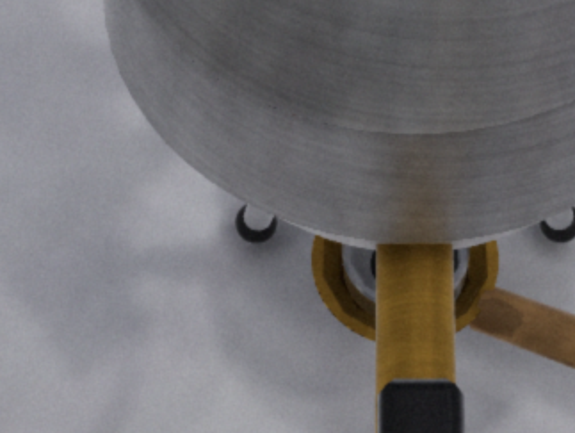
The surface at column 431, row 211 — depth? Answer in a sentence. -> The depth is 17.4 cm.
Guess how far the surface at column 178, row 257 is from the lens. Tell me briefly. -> Estimated at 37.7 cm.
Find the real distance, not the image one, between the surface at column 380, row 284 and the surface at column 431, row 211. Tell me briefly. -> About 1.8 cm, straight-line.
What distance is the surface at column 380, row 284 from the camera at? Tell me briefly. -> Estimated at 18.5 cm.
